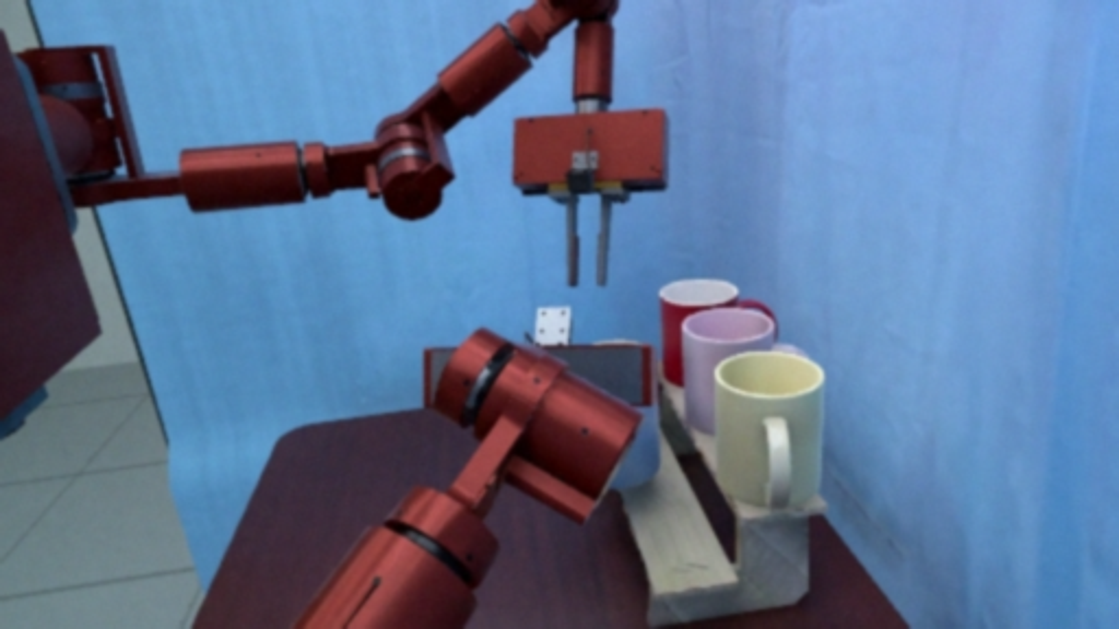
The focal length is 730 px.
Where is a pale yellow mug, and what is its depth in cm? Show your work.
Pixel: (755, 453)
Endpoints: (715, 430), (821, 430)
Size in the image = 821 - 715 = 106 px
Physical size ≈ 7.8 cm
Depth = focal length * physical size / size in the image = 730 * 7.8 / 106 = 53.7 cm
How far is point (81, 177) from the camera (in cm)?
70.9
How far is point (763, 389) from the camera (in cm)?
61.2
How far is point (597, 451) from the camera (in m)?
0.339
